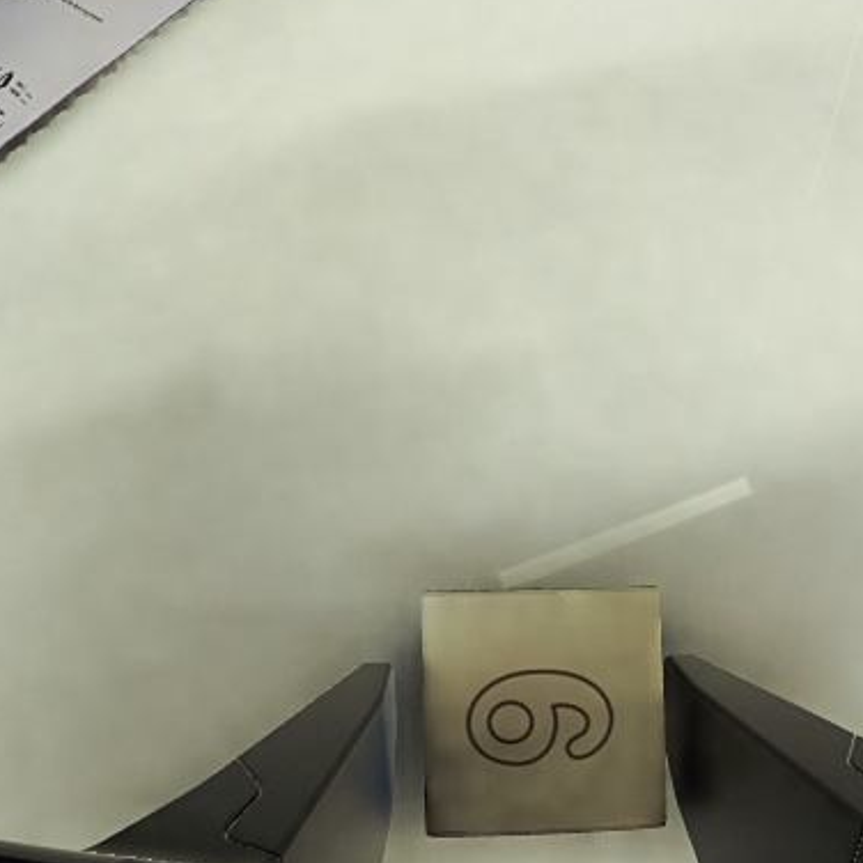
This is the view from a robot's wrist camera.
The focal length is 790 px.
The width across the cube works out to 29mm.
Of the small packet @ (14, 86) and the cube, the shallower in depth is the cube.
